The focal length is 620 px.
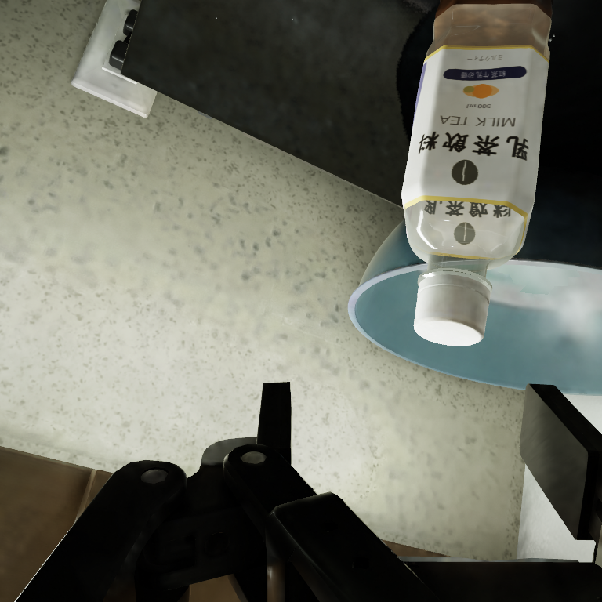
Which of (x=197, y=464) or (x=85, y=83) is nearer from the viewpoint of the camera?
(x=197, y=464)

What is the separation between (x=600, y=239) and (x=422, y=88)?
16.2cm

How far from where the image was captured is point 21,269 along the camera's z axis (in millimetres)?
501

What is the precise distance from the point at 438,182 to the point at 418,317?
0.195ft

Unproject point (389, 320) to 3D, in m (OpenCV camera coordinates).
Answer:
(0.087, 0.020, 0.603)

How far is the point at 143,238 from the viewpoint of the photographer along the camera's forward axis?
0.549 metres

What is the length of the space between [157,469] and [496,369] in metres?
0.571

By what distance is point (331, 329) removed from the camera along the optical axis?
1.980 ft

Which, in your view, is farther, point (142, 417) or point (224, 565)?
point (142, 417)

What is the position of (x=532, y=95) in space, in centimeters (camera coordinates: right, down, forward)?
(10.6, -9.4, 28.2)

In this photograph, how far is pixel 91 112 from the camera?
557mm

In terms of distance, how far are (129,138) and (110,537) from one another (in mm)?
521

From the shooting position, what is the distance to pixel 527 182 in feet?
0.877

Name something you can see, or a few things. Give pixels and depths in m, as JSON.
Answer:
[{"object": "bottle", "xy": [481, 201], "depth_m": 0.264}]

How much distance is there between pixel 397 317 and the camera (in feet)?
1.998

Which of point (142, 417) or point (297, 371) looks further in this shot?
point (297, 371)

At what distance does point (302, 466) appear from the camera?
21.97 inches

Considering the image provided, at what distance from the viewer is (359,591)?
3.15 inches
